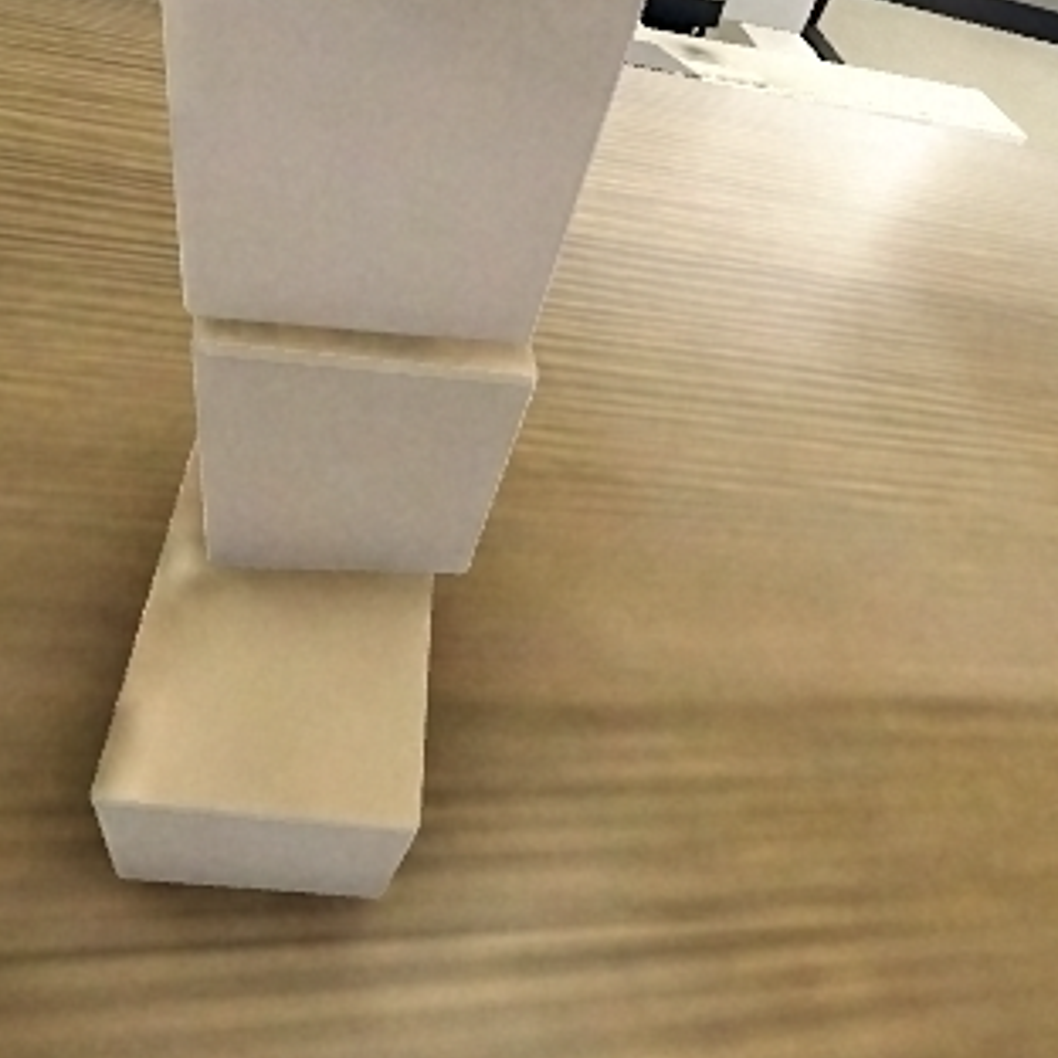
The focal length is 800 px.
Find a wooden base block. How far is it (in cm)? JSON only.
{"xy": [222, 690], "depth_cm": 7.8}
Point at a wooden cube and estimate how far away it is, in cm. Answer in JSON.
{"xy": [289, 428], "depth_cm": 7.0}
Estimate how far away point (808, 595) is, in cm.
13.7
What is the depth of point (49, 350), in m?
0.131
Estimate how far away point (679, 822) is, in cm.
10.7
